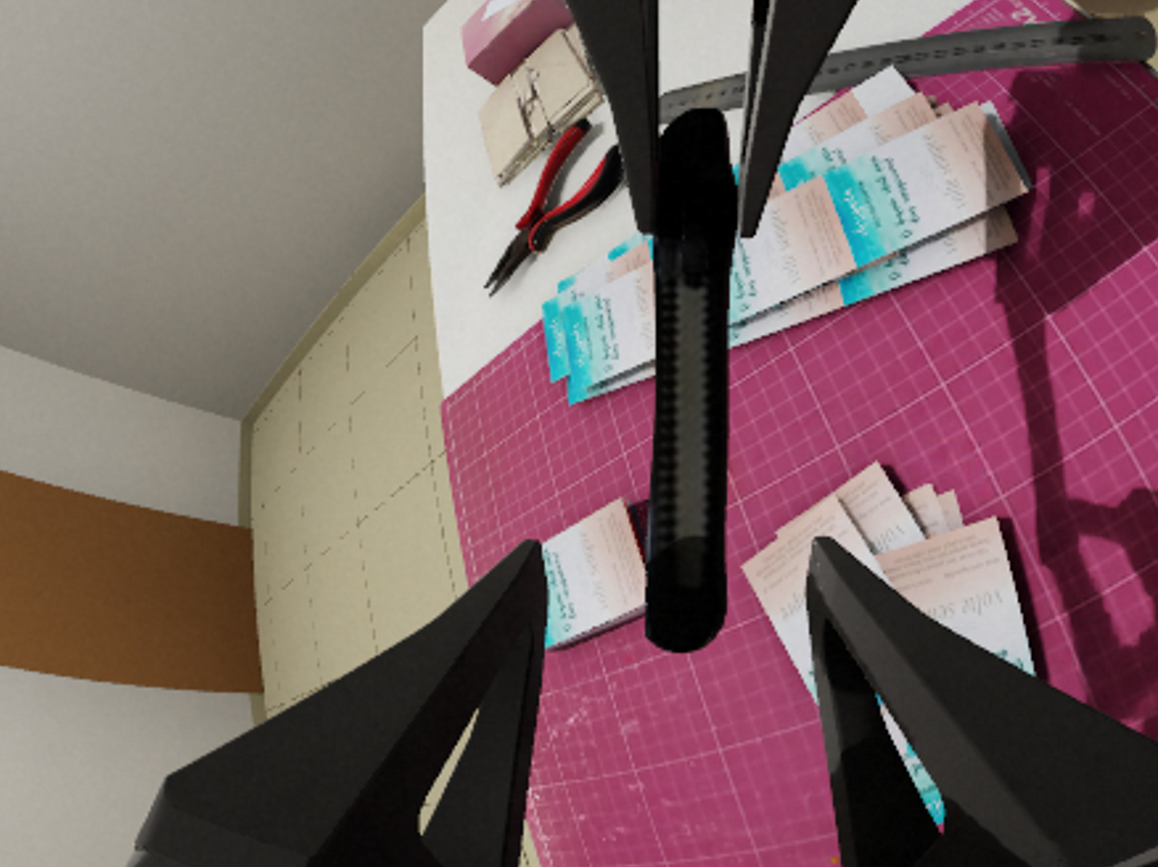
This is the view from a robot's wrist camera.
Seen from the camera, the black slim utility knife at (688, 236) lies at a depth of 5.5 inches.
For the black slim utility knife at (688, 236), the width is 0.6 inches.
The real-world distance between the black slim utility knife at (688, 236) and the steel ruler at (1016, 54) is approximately 8.7 inches.
